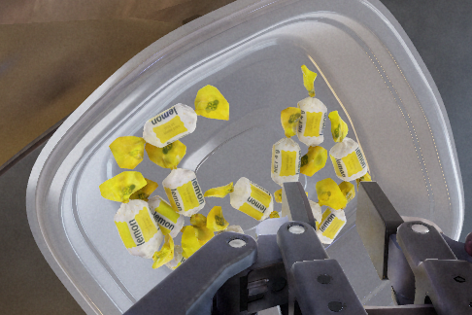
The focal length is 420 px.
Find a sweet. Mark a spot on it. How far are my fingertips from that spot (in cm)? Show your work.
Where the fingertips would meet: at (328, 203), depth ≈ 17.1 cm
Sweet: at (280, 173), depth ≈ 21.7 cm
Forward = object depth - fingertip depth = 21.7 - 17.1 = 4.6 cm
Right of the fingertips ≈ -1.8 cm
Down from the fingertips ≈ -1.0 cm
Distance = √(forward² + right² + down²) = √(4.6² + (-1.8)² + (-1.0)²) = 5.0 cm
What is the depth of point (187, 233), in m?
0.214
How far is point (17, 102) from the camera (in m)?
0.860
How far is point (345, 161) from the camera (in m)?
0.223
